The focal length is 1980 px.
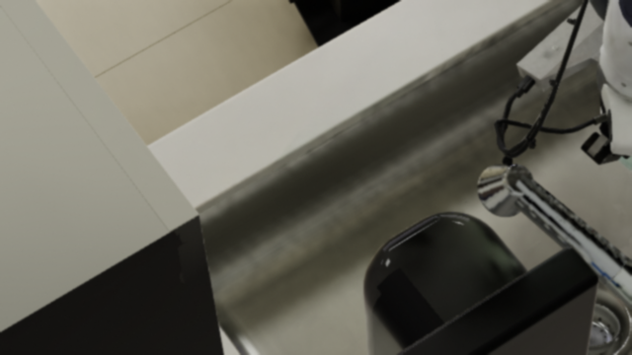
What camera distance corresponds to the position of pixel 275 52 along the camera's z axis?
10.644 ft

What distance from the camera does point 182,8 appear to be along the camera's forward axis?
129.95 inches

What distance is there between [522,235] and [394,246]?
2.720ft

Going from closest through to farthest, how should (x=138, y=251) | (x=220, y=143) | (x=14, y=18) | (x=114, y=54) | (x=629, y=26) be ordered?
(x=138, y=251)
(x=14, y=18)
(x=629, y=26)
(x=220, y=143)
(x=114, y=54)

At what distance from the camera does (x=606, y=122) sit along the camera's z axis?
2.04 m

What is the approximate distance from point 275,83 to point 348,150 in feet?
0.36

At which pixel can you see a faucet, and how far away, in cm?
(503, 188), 189.3 cm

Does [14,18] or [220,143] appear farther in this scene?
[220,143]

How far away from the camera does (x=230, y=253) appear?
7.227 feet

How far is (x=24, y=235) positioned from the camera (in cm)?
100.7

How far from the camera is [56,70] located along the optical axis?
1.06 meters

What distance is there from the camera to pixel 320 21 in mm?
3157

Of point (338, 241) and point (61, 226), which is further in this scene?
point (338, 241)

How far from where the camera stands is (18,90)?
1.06 meters

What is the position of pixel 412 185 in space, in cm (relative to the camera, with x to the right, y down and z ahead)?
(11.1, 1.0, 227.2)

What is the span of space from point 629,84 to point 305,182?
0.43 meters

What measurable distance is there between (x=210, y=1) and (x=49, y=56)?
225.2 cm

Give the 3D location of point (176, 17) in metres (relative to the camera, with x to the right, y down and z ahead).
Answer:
(-0.232, -0.267, 3.292)
